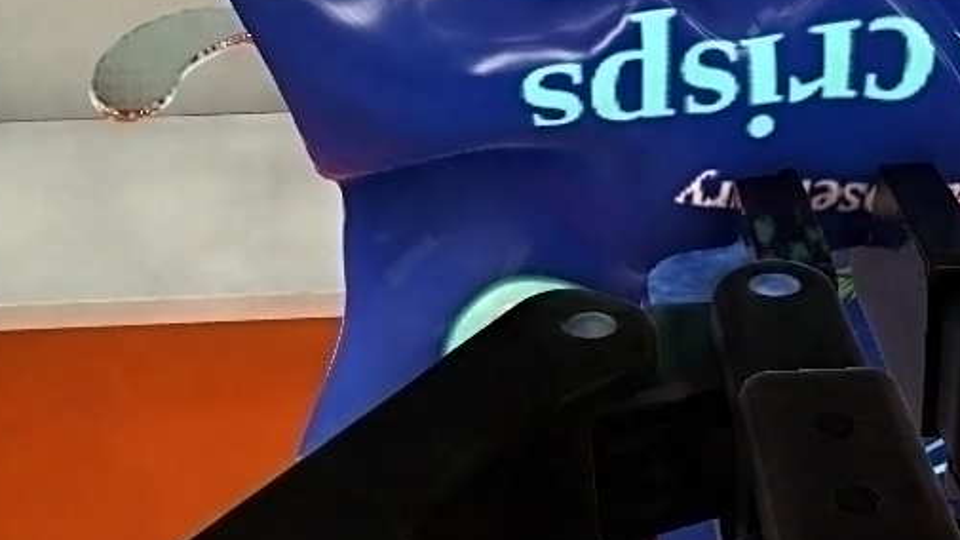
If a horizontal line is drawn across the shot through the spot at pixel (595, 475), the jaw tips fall above it.
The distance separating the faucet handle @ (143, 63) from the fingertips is 34.2cm.
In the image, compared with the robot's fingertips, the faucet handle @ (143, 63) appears higher.
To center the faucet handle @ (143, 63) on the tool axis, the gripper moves 17.1cm left and 7.6cm down.
